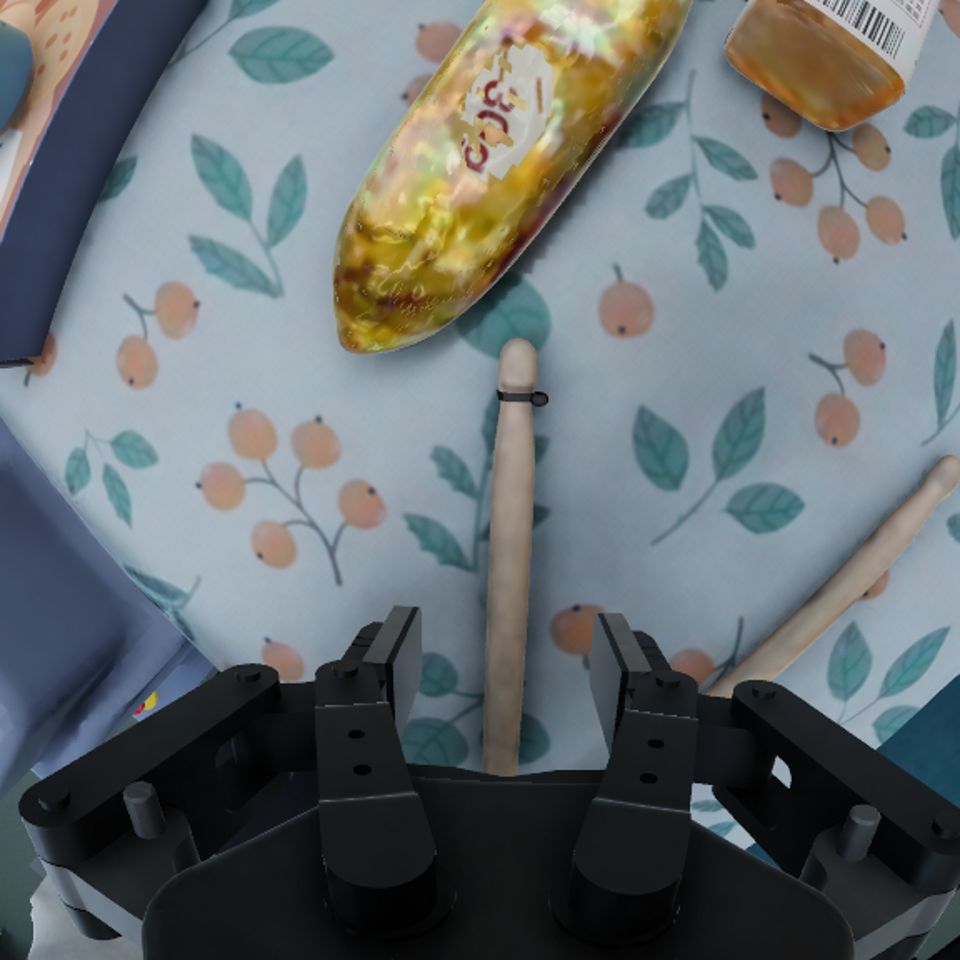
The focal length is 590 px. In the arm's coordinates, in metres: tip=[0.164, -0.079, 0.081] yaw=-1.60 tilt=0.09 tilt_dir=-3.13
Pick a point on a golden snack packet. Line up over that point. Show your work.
Golden snack packet: at (604, 64)
Where the gripper would land: (508, 559)
Error right in the picture ~ 0.024 m
Error up in the picture ~ 0.167 m
Picture right, in the arm's axes = (cos(yaw), sin(yaw)) = (cos(-1.60), sin(-1.60)) = (-0.029, -1.000)
Picture up, in the arm's axes = (-sin(yaw), cos(yaw)) = (1.000, -0.029)
Move = error right * picture right + error up * picture up = 0.024 * (-0.029, -1.000) + 0.167 * (1.000, -0.029) = (0.166, -0.029) m
Goal = tip + move = (0.164, -0.079) + (0.166, -0.029) = (0.330, -0.108) m
Length of the move = sqrt(0.166**2 + (-0.029)**2) = 0.169 m
Lined up before the move (within 0.02 m)? 0.169 >= 0.02, so no
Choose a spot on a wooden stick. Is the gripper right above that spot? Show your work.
Wooden stick: at (515, 510)
Where the gripper would land: (508, 559)
Error right in the picture ~ 0.001 m
Error up in the picture ~ 0.018 m
Picture right, in the arm's axes = (cos(yaw), sin(yaw)) = (cos(-1.60), sin(-1.60)) = (-0.029, -1.000)
Picture up, in the arm's axes = (-sin(yaw), cos(yaw)) = (1.000, -0.029)
Move = error right * picture right + error up * picture up = 0.001 * (-0.029, -1.000) + 0.018 * (1.000, -0.029) = (0.018, -0.002) m
Goal = tip + move = (0.164, -0.079) + (0.018, -0.002) = (0.182, -0.081) m
Length of the move = sqrt(0.018**2 + (-0.002)**2) = 0.018 m
Lined up (within 0.02 m)? 0.018 < 0.02, so yes
